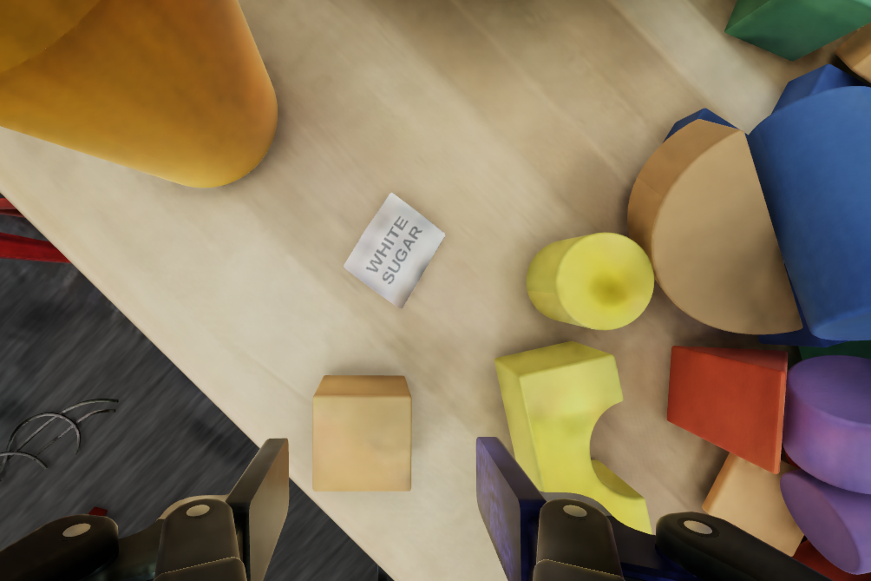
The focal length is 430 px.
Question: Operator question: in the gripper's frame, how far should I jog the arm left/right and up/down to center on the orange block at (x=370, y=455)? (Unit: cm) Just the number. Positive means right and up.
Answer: (-0.4, -1.1)

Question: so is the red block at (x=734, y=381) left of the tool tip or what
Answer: No

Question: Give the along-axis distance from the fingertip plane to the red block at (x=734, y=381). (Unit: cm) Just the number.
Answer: 3.6

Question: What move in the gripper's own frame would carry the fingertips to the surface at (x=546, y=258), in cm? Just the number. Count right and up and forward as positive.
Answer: (6.9, 6.4, 5.3)

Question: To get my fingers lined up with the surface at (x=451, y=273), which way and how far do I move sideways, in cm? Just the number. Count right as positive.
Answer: 3.3

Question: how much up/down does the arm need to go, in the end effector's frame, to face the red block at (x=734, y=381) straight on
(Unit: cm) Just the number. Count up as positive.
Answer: 1.7

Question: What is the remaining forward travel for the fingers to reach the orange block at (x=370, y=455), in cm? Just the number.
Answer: 3.6

